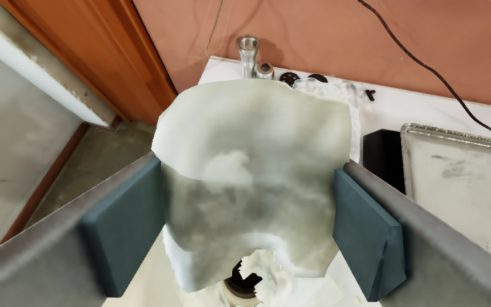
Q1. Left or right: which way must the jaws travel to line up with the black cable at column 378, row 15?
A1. right

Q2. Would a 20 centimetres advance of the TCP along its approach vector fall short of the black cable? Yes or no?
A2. yes

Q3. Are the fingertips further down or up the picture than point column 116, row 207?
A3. up

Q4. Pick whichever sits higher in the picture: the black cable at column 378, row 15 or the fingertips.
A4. the black cable at column 378, row 15

